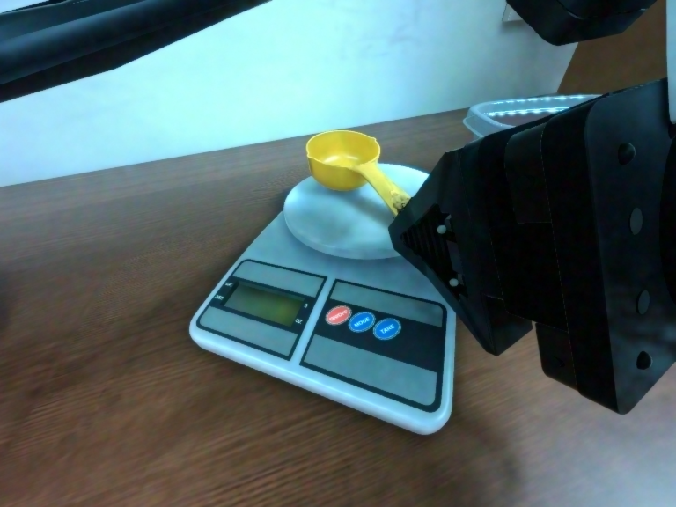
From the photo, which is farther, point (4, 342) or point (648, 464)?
point (4, 342)

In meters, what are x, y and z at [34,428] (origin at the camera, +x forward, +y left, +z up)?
(0.124, 0.159, -0.092)

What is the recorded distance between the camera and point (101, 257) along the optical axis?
0.746ft

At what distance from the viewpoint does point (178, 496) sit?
10.0 cm

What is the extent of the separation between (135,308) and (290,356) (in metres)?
0.14

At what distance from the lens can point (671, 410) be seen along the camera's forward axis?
0.360 ft

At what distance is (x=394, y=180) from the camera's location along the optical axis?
220 mm

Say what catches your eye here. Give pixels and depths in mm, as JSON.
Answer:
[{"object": "yellow measuring scoop", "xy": [337, 159], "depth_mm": 240}]

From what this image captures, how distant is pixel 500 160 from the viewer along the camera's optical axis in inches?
2.46

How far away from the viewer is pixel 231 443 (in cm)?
11.3

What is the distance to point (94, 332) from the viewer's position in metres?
0.17

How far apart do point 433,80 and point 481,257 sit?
22.48 inches

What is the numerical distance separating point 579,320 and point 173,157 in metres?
0.55

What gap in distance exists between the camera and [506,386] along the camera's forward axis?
0.400 feet

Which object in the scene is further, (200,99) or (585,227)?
(200,99)

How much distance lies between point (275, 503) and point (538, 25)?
18.9cm

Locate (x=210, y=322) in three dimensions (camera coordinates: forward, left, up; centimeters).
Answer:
(14.4, 7.8, -4.2)

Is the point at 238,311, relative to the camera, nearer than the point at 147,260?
Yes
